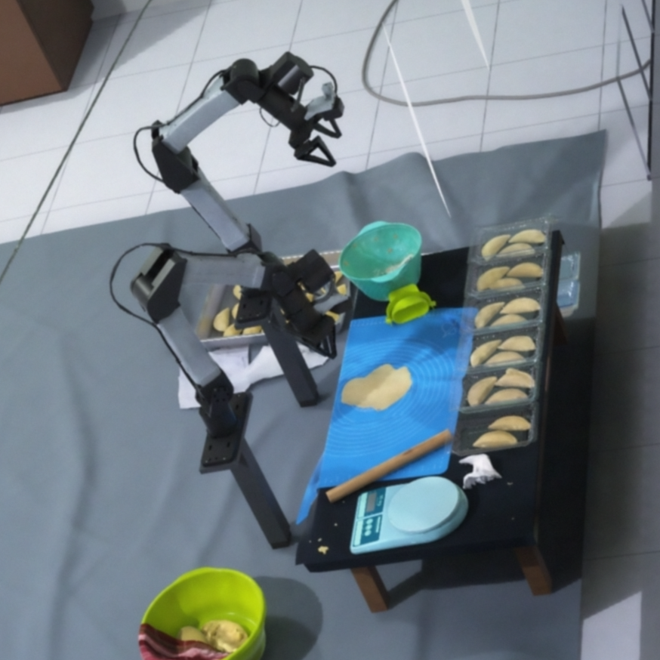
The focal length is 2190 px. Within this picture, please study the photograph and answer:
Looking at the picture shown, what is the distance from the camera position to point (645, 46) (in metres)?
5.675

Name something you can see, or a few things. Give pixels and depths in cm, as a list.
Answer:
- mint digital kitchen scale (409,509): 423.7 cm
- red striped cloth (170,655): 444.0 cm
- clear plastic tray (471,388): 445.7 cm
- teal plastic bowl (371,273): 487.6 cm
- flattened dough sheet (390,380): 459.9 cm

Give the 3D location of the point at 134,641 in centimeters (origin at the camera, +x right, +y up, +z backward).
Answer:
(-40.9, -65.0, -458.2)

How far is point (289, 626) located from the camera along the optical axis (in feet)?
14.693

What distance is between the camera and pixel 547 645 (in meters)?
4.217

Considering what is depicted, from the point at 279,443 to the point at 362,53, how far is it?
5.100ft

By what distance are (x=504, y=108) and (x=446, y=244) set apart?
0.557 metres

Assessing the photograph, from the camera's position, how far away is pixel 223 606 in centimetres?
454.6

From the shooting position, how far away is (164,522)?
482.8 centimetres

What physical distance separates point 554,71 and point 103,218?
1.257m

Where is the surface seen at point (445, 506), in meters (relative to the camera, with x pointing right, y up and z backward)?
(0.223, -0.338, -4.208)

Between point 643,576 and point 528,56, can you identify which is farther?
point 528,56

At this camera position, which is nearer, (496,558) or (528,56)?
(496,558)

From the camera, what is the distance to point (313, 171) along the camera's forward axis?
18.724ft

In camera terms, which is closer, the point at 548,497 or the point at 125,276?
the point at 548,497

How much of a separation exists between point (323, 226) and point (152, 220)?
0.520m

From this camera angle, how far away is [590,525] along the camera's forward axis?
4444 mm

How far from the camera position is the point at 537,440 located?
14.140 feet
